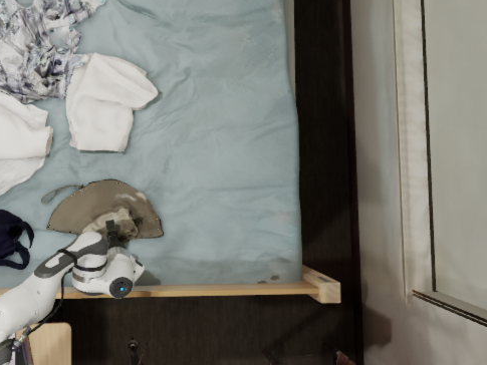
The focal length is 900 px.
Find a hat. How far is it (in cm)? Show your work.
Position in the image: (98, 200)
Edges: (49, 220), (152, 205)
Apparent size = √((152 - 49)² + (220 - 205)²) = 104 px
Physical size ≈ 33.8 cm
Distance from the camera = focal length · physical size / apparent size = 900 · 33.8 / 104 = 292.5 cm
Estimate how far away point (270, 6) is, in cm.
306.7
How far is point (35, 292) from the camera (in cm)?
241.4
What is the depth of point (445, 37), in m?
2.885
